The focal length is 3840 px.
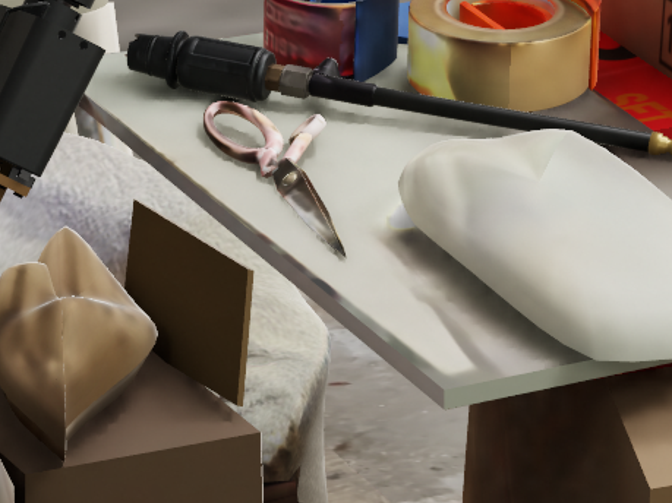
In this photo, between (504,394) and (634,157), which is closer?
(504,394)

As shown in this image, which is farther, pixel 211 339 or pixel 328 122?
pixel 328 122

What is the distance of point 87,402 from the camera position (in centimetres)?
208.1

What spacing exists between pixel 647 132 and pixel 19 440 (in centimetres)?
61.4

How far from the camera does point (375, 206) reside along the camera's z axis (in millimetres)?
2408

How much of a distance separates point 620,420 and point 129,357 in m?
0.297

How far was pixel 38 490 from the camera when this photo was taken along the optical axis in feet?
6.758

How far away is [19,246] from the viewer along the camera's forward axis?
3019 mm

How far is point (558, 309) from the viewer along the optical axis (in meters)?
2.206

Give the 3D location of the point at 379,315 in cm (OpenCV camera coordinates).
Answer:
(2.6, 3.7, 225.7)

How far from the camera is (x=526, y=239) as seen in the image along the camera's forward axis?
2.259 meters

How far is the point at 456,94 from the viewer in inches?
101.01

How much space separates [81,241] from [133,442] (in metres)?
0.173

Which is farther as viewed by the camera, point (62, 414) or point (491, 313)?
point (491, 313)

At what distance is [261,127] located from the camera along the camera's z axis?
2489 mm

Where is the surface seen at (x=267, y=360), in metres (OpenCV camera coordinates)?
(-0.051, 0.081, 2.850)

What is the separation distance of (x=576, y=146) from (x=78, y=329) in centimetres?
38.5
